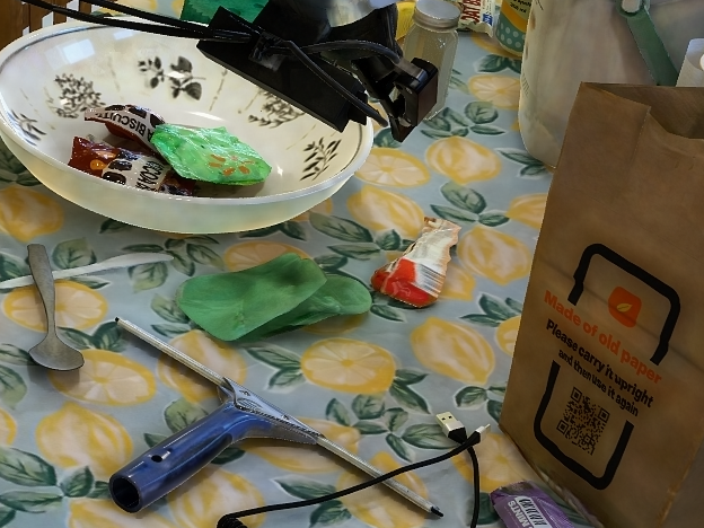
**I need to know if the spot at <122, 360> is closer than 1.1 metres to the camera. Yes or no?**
no

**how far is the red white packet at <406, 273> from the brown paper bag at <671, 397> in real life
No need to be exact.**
0.3 metres

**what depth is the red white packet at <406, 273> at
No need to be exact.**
1.8 metres

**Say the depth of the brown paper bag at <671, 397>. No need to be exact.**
1.5 metres

